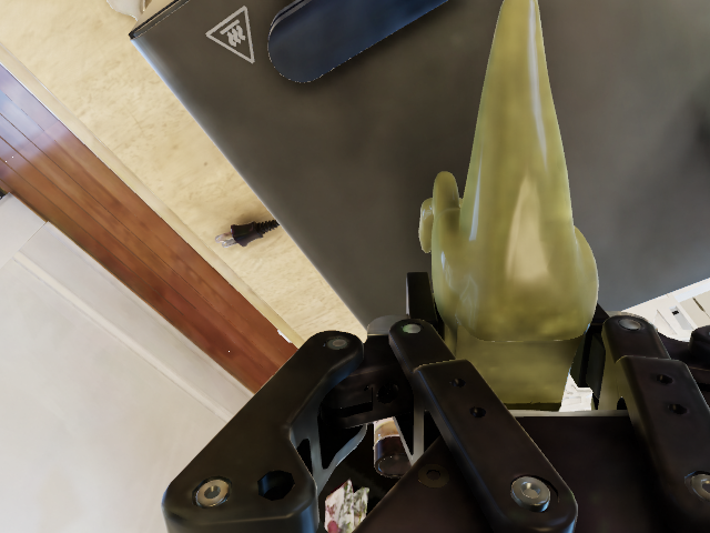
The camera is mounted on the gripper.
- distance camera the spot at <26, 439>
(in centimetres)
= 122.9
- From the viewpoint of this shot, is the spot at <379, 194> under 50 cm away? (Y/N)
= Y
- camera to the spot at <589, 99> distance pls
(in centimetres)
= 17.1
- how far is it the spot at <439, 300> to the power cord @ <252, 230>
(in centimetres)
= 32.3
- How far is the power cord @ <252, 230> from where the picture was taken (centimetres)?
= 43.3
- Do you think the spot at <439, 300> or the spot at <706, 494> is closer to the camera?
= spot at <706, 494>
